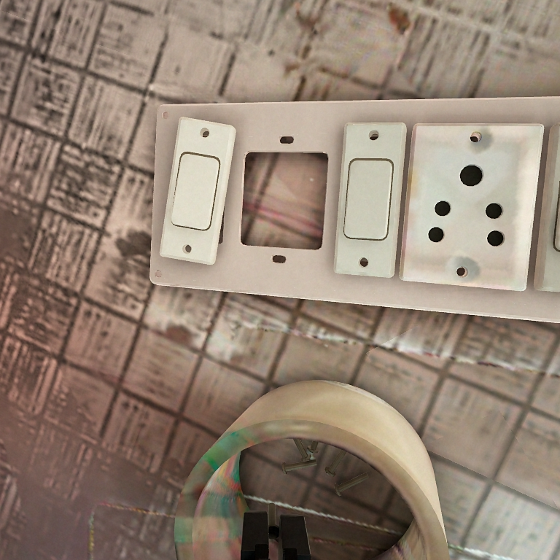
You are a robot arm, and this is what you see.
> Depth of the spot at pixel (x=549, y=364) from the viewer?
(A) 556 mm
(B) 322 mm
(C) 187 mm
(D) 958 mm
C
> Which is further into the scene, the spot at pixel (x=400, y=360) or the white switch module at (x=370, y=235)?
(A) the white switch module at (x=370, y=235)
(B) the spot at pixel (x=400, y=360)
B
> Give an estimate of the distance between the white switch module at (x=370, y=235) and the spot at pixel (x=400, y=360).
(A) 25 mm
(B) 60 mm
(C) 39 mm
B
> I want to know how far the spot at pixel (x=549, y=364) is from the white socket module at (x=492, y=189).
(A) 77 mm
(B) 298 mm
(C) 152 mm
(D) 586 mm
A
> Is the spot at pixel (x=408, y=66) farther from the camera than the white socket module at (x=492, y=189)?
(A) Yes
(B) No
A
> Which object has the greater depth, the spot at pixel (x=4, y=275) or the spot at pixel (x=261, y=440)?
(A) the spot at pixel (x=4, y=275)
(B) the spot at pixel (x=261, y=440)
A
